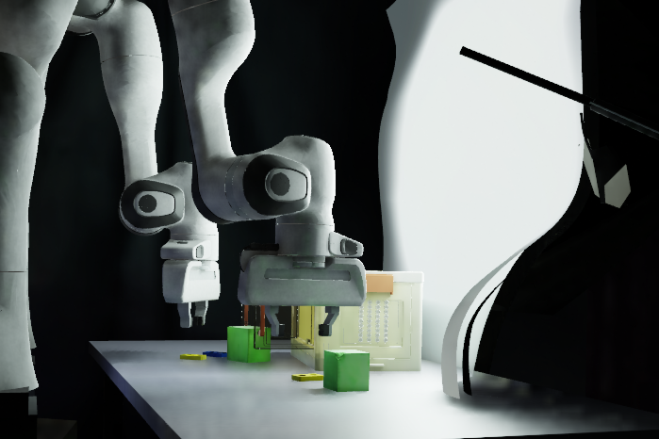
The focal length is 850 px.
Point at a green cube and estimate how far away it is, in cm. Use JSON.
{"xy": [347, 371], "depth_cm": 118.2}
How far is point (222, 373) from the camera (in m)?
1.362
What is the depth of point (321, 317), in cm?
141.2
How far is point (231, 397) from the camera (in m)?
1.116
